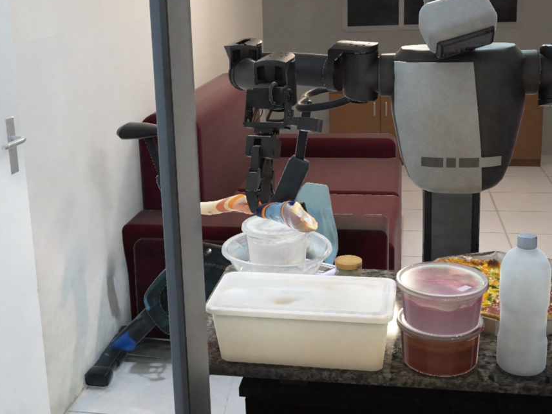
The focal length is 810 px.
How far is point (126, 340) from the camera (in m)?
3.328
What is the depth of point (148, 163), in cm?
368.5
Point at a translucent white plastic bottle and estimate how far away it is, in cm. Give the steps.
Location: (524, 303)
Edges: (521, 375), (526, 249)
Size in the image = √((526 - 521)² + (375 - 249)²) = 126 px
True size ≈ 22.2 cm
Depth = focal length × true size / size in the image = 810 × 22.2 / 126 = 142.7 cm
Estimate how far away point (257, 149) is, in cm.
176.3
